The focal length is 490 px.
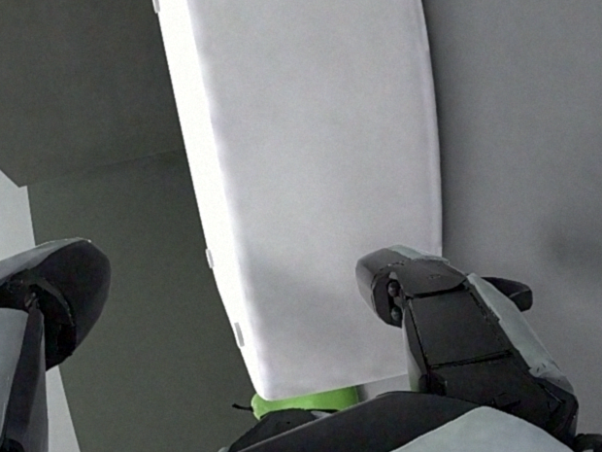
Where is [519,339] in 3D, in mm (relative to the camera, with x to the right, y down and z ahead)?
(39, 20, 79)

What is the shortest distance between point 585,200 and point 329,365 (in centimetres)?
14.2

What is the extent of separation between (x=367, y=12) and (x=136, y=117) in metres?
0.919

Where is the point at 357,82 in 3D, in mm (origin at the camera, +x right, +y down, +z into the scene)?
(23, -55, 182)

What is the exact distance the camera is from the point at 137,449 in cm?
107.5

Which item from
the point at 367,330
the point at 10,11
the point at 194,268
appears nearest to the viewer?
the point at 367,330

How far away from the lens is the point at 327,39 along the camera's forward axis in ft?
0.574

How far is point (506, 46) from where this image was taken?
0.463ft

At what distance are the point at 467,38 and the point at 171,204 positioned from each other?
116.1 cm

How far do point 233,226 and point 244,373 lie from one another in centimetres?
105.2

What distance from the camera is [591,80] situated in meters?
0.112

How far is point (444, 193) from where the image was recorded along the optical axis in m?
0.204

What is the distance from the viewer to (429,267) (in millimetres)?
122

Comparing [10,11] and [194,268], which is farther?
[194,268]

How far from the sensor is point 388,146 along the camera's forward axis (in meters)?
0.193

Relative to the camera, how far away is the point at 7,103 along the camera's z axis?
76.5cm

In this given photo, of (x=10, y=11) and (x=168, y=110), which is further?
(x=168, y=110)
